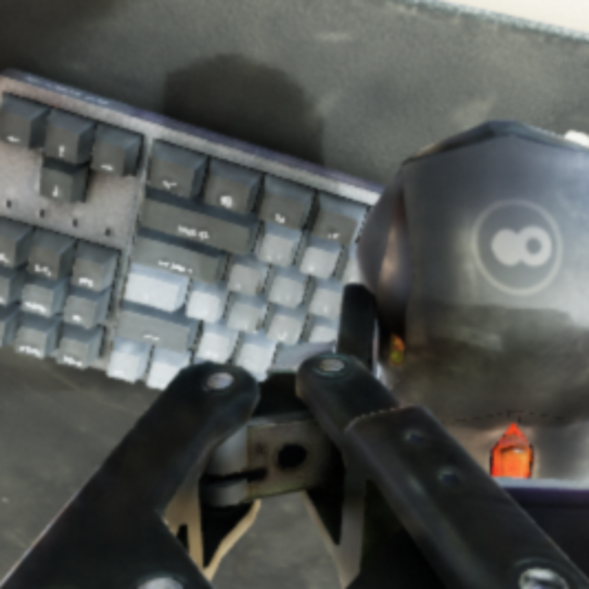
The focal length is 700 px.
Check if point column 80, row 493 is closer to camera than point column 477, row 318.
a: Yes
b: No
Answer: a
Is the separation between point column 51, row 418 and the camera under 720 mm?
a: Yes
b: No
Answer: a
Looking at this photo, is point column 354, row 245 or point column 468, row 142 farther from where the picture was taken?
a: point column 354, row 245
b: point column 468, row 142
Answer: a
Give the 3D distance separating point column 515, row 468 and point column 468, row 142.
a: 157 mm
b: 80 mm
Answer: b
